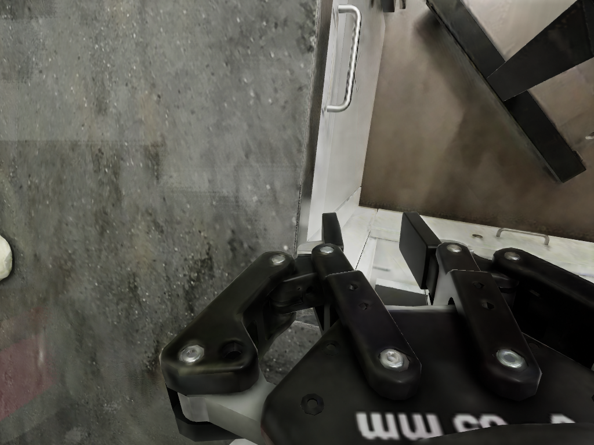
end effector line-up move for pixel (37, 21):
left by 29.0 cm, up by 11.6 cm
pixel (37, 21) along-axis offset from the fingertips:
20.9 cm
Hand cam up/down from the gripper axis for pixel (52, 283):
down
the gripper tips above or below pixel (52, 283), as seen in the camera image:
above
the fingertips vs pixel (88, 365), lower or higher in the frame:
higher
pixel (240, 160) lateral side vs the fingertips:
left
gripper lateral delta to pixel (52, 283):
left by 33.1 cm
